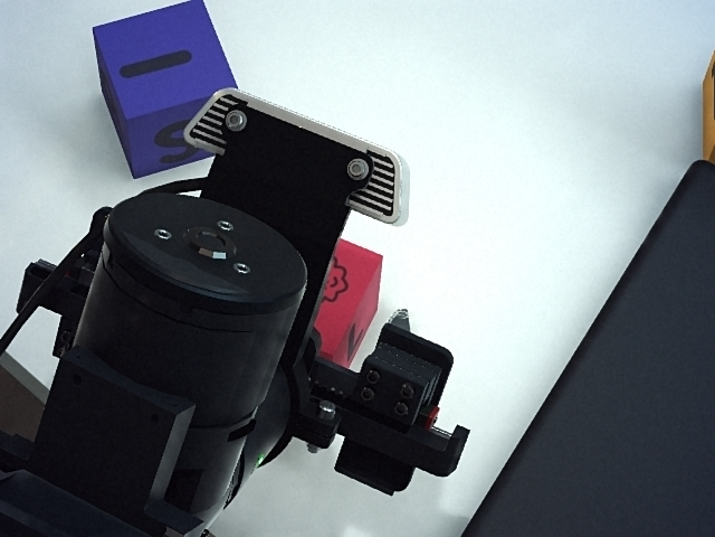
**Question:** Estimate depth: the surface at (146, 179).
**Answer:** The surface at (146, 179) sits about 81.8 centimeters away.

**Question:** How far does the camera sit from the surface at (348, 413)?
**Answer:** It's roughly 65.6 centimeters from the lens.

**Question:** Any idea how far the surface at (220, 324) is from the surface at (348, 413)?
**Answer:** About 13.9 centimeters apart.

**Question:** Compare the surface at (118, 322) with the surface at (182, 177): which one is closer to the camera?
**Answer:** The surface at (118, 322) is the nearer one.

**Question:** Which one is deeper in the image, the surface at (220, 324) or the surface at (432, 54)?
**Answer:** The surface at (432, 54) sits farther back.

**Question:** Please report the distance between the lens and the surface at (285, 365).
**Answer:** Depth: 63.9 centimeters.

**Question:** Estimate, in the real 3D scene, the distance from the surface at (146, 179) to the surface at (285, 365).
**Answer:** ~20.4 centimeters

